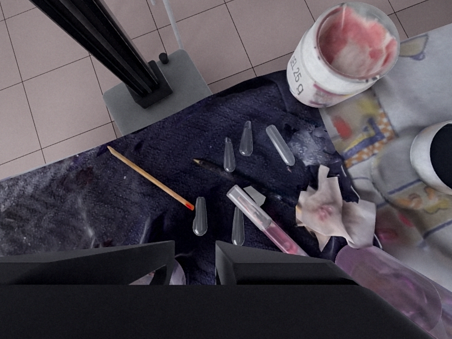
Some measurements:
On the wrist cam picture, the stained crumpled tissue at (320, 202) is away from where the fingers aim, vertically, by 2.1 centimeters up.
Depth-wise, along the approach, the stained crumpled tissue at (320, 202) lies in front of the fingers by 3.6 centimeters.
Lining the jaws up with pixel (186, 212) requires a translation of 1.5 centimeters to the left and 0.9 centimeters up.
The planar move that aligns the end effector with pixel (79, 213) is 11.5 centimeters to the left and 0.7 centimeters up.
